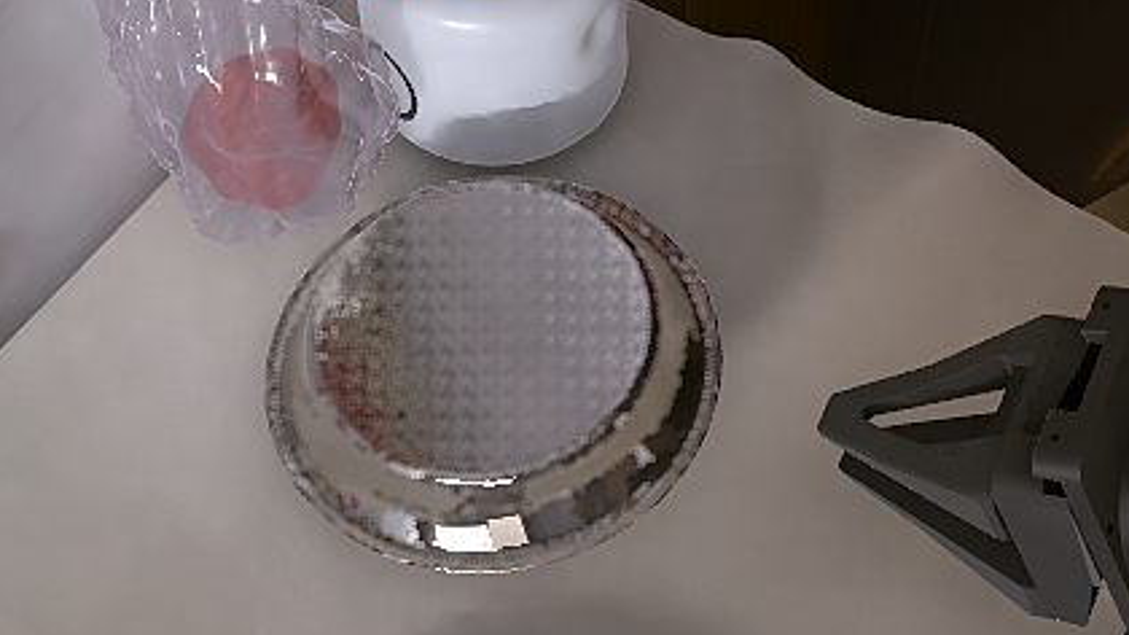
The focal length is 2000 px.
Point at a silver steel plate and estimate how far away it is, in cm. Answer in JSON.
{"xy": [487, 391], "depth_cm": 66.2}
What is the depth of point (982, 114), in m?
1.270
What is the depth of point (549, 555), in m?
0.652
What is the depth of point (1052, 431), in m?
0.529
